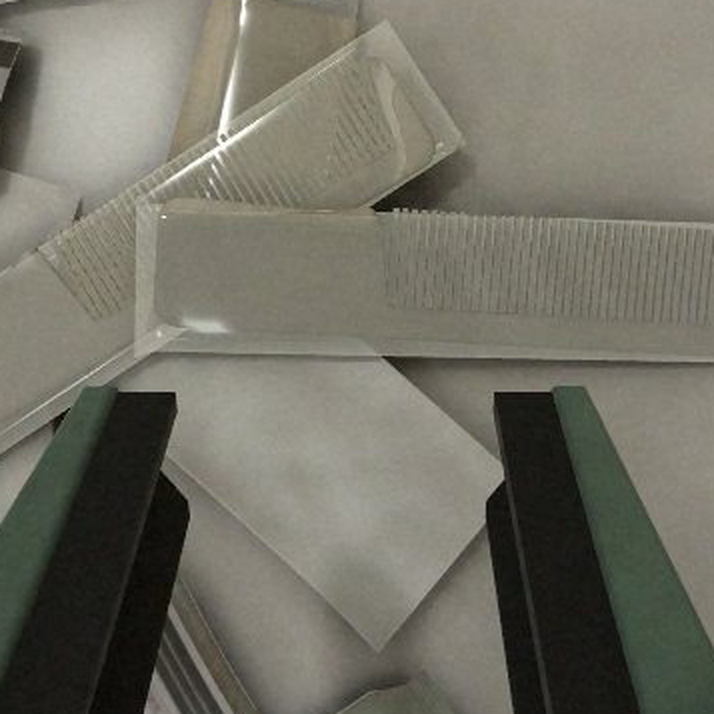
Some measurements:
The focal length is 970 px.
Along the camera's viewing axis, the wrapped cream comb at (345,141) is 214 mm out.
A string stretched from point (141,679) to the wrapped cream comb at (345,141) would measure 134 mm.
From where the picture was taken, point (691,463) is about 229 mm away.
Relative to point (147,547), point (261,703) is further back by 105 mm.
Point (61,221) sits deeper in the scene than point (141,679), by 118 mm.
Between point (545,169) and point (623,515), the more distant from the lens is point (545,169).
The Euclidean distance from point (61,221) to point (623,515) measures 166 mm.
